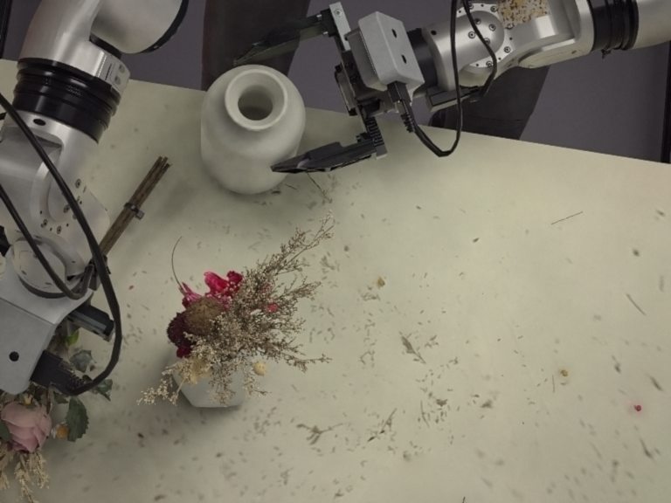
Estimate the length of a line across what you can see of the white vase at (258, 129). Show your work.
Physical size ≈ 7.6 cm
Edges: (200, 129), (303, 129)
Size in pixels = 303 − 200 = 103 px
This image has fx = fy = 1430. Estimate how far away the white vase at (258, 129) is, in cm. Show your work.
Depth = focal length × physical size ÷ size in pixels = 1430 × 7.6 ÷ 103 = 105.5 cm
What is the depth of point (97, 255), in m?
0.86
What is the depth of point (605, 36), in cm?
107.9
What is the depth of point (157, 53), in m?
1.97
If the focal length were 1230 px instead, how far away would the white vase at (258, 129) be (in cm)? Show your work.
Depth = focal length × physical size ÷ size in pixels = 1230 × 7.6 ÷ 103 = 90.8 cm
